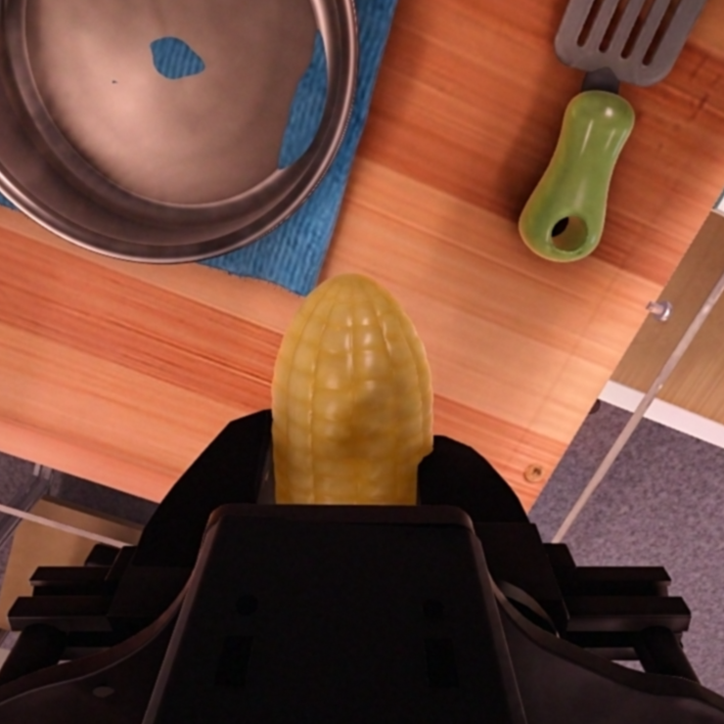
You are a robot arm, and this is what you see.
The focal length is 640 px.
From the camera's point of view, how much farther is the yellow corn cob at <370, 346> than the spot at <657, 676>? Tell me briefly. Depth difference is 1.2 inches.
How far does the camera sit from the spot at <167, 149>? Tell me briefly. Looks like 7.0 inches.
I want to know how far the spot at <167, 149> is from the yellow corn cob at <370, 346>. Tell me briefly. They're about 4.1 inches apart.
Of the spot at <275, 535> and the spot at <711, 63>, which has the smaller depth? Tell me briefly. The spot at <275, 535>, it seems.
How far is the spot at <441, 9> away from the spot at <711, 63>? Tell me briefly. ~3.0 inches
